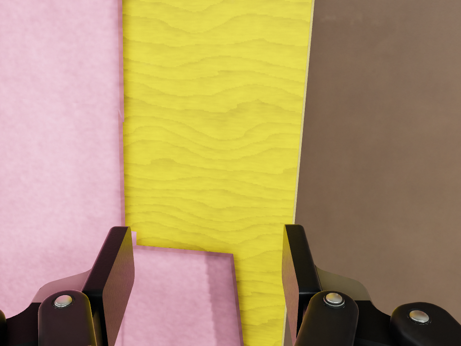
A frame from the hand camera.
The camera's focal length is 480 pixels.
Q: how much to move the arm left or right and up or down so it lines up with the point at [4, 79]
No need to be exact. Spell it out.
A: ten centimetres left, then four centimetres up
Q: Along the gripper's forward direction, how far do the fingertips have left to the point at [412, 147]? No need to be exact. Spell it out.
A: fourteen centimetres
Q: For this image, determine the depth of the point at [394, 228]. No need to be exact. Spell it out.
A: thirty-two centimetres
Q: How far does the hand have to reach forward to get level with the point at [4, 79]? No need to be exact. Spell it out.
A: nine centimetres
